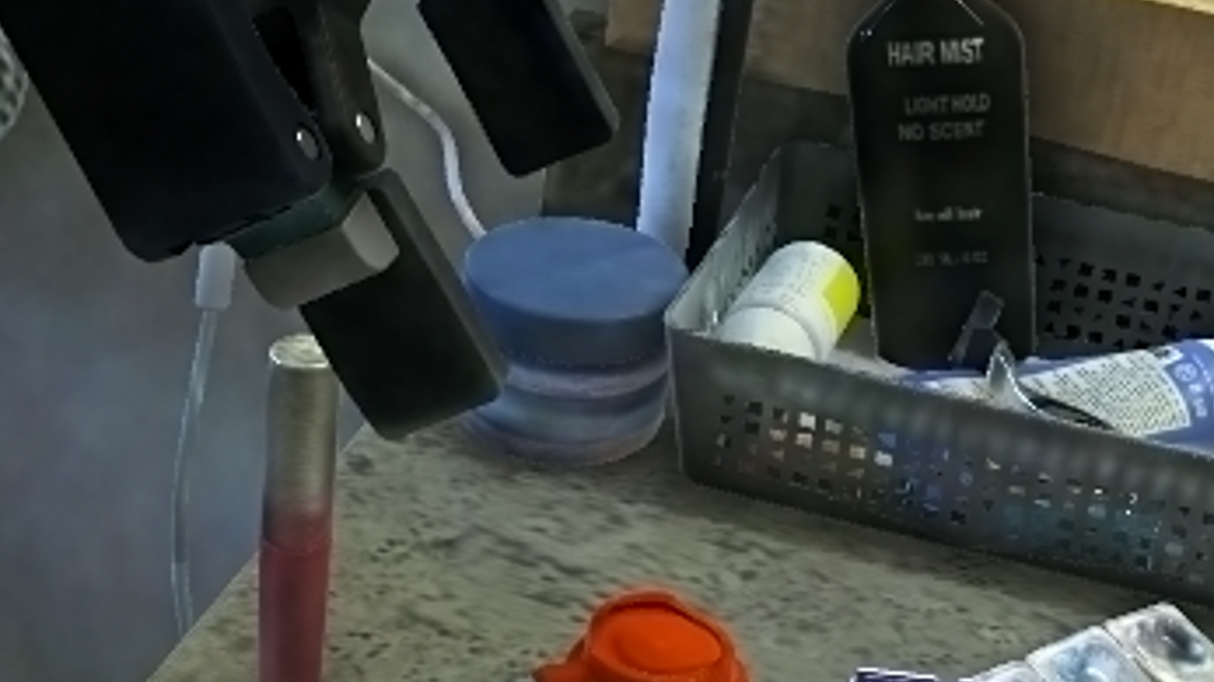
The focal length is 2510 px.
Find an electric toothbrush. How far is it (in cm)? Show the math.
Pixel: (673, 152)
Endpoints: (658, 51), (744, 64)
Apparent size = √((744 − 658)² + (64 − 51)²) = 87 px
True size ≈ 2.8 cm
Depth = focal length × true size / apparent size = 2510 × 2.8 / 87 = 80.8 cm
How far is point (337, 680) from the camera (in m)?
0.673
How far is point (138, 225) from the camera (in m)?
0.328
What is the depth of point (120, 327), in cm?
100.7
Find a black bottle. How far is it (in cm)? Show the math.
Pixel: (942, 92)
Endpoints: (857, 186), (1028, 172)
Apparent size = √((1028 − 857)² + (186 − 172)²) = 172 px
True size ≈ 5.8 cm
Depth = focal length × true size / apparent size = 2510 × 5.8 / 172 = 84.6 cm
